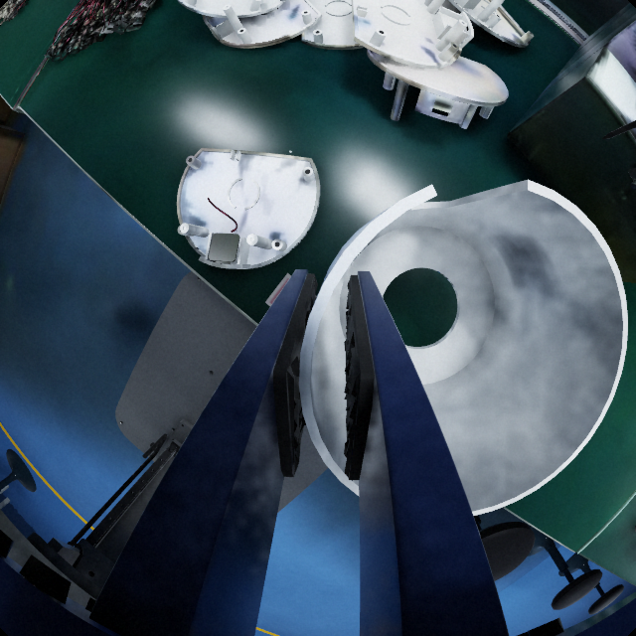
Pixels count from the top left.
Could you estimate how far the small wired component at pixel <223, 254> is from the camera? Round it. The small wired component at pixel <223, 254> sits about 0.15 metres away.
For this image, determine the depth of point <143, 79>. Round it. Maybe 0.15 metres.
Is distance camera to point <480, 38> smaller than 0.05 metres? No
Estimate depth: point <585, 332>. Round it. Somewhere near 0.06 metres.
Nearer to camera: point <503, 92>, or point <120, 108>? Looks like point <503, 92>.
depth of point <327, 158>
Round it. It's about 0.15 metres away.
